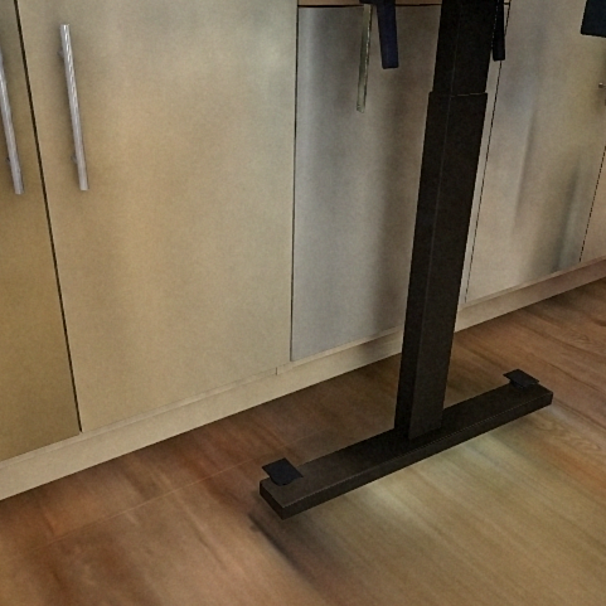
(1) How far does the spot at pixel (326, 541) lie from the point of view of this shot? Answer in centimeters.
Solution: 109.0
(2) Please tell me whether the spot at pixel (76, 597) or the spot at pixel (316, 465) is farther from the camera.
Solution: spot at pixel (316, 465)
(3) How far away does the spot at pixel (262, 541) sit from the point where this was shot? Answer in centimeters.
Solution: 108.7
(4) Estimate the real-world distance between the spot at pixel (76, 597) and the cabinet door @ (203, 237). Answer in centimeters.
Solution: 54.9
(5) Where along the depth axis is the cabinet door @ (203, 237), counting from the camera? Answer in centimeters.
Solution: 110.6
